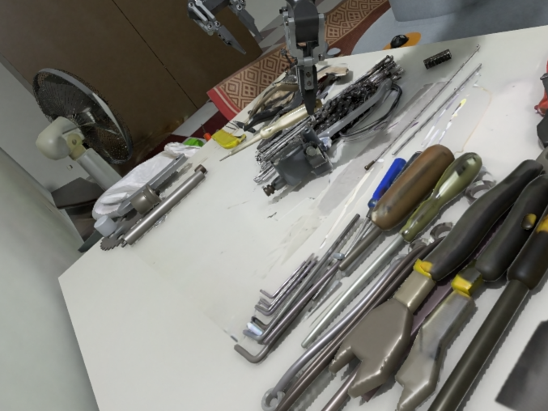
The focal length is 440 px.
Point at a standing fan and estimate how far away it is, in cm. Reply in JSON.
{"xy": [68, 108], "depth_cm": 157.2}
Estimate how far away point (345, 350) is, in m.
0.35
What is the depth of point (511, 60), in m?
0.57
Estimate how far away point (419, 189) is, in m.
0.45
